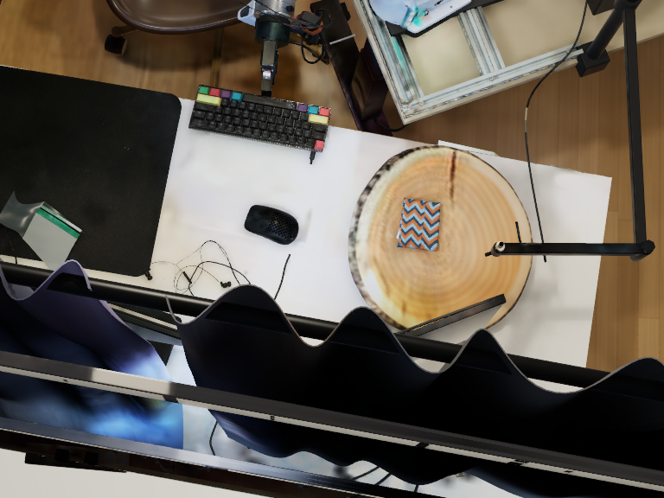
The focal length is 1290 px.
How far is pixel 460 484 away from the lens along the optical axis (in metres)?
2.601

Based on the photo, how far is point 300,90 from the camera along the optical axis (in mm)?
3551

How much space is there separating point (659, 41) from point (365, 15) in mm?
1196

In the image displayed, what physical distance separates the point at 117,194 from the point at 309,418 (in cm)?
159.0

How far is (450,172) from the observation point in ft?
8.716

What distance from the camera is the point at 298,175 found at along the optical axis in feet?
8.954

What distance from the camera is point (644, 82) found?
3606 millimetres

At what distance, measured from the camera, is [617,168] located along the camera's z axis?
11.634 feet

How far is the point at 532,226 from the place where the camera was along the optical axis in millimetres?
2730

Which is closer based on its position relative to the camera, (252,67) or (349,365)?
(349,365)

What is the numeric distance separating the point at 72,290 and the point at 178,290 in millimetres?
1566

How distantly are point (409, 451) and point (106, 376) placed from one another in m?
0.899

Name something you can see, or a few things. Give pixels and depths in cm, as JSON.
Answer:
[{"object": "black keyboard", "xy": [248, 113], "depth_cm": 272.3}, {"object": "black computer mouse", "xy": [260, 221], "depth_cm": 267.2}, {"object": "zigzag patterned pouch", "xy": [420, 228], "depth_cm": 262.3}]

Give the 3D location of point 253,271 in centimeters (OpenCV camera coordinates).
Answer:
(-16.3, 4.6, 267.9)

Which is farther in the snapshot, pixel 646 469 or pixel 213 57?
pixel 213 57

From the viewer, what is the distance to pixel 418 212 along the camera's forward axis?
8.616 ft

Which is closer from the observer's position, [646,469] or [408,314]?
[646,469]

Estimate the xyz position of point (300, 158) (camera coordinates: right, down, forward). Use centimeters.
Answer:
(-6.7, -19.2, 273.8)
